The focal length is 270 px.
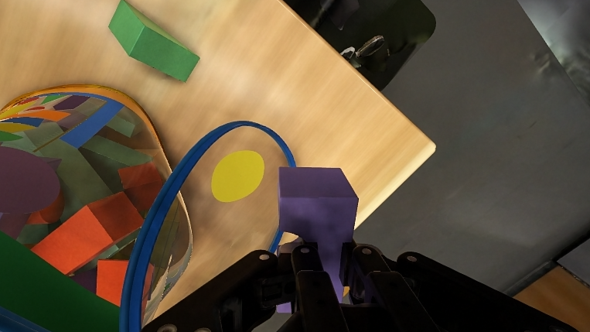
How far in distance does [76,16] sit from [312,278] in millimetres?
405

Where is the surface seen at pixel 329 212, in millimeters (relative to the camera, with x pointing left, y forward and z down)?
(-16, 127, 22)

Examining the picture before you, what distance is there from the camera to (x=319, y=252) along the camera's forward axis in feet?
0.444

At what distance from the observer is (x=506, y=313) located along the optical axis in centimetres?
8.7

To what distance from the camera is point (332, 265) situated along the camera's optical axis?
0.139 meters

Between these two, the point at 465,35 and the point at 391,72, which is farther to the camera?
the point at 465,35

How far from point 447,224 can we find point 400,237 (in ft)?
1.002

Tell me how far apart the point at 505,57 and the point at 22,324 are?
5.939 feet

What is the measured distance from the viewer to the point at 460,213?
1.707 m

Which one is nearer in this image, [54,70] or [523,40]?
[54,70]

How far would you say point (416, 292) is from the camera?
116 millimetres

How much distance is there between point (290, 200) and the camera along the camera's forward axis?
0.123 meters

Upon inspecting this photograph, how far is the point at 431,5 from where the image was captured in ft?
4.159

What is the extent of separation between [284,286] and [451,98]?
1.598 meters

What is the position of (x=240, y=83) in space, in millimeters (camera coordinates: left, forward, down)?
(73, 361, -108)

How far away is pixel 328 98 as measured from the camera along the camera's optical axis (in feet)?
1.242

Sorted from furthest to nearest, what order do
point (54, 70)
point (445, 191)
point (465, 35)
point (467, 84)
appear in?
point (445, 191) > point (467, 84) > point (465, 35) > point (54, 70)
